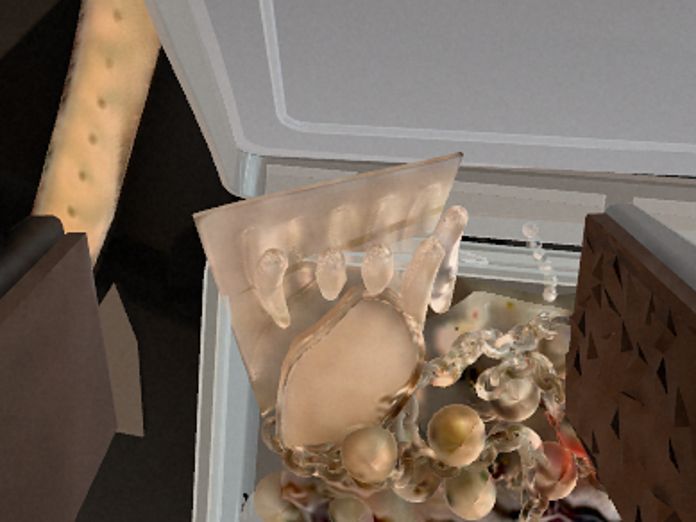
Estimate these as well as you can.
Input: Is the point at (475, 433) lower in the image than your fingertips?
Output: Yes.
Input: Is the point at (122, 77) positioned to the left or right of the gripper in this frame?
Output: Left, no doubt.
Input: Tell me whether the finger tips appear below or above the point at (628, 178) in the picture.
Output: The finger tips appear below the point at (628, 178) in the picture.
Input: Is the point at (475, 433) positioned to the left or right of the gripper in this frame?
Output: Right, no doubt.
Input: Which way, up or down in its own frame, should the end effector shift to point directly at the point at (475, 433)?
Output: Move down.
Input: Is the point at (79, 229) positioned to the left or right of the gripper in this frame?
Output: Left, no doubt.
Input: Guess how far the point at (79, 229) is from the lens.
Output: I'd say 6.2 inches.
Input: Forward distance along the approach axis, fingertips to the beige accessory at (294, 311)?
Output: 1.5 inches or so.
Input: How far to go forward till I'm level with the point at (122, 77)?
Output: Roughly 3.2 inches.
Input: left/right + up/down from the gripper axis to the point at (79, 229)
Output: Move 2.1 inches left and 0.5 inches down.
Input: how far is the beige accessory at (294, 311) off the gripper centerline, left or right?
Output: From here, 0.3 inches left.
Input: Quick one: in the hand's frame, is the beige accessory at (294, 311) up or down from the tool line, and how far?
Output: Move the gripper 0.6 inches down.
